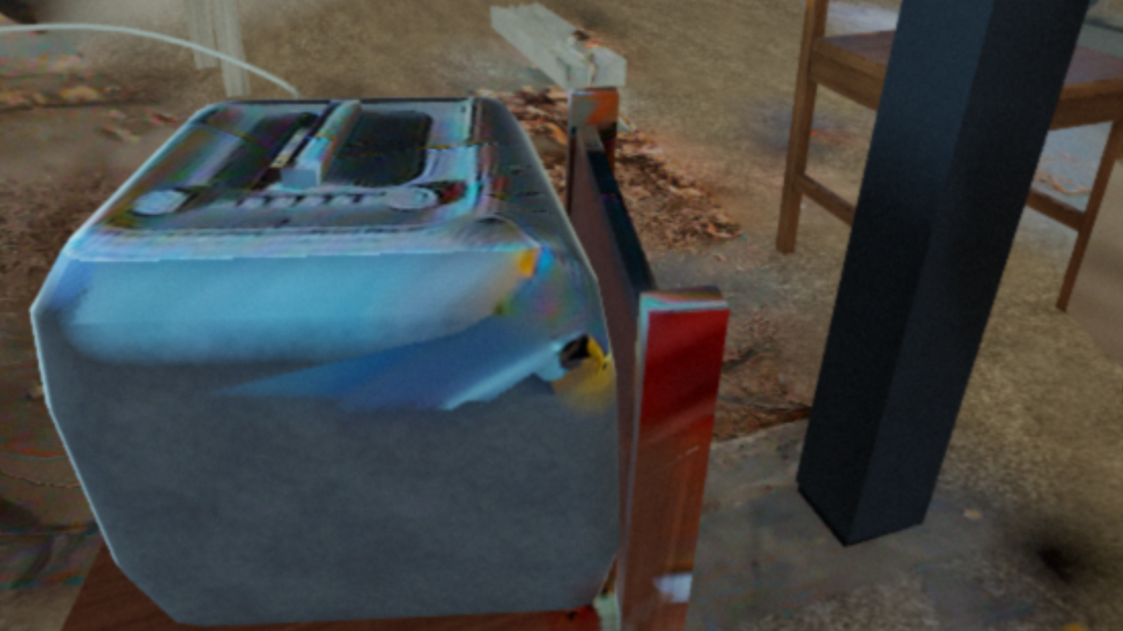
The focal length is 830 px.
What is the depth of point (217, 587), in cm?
53.5
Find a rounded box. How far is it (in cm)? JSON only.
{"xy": [391, 386], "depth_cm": 46.4}
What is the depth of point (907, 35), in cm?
83.8
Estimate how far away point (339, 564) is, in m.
0.526
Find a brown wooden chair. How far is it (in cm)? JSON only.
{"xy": [850, 72], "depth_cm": 142.1}
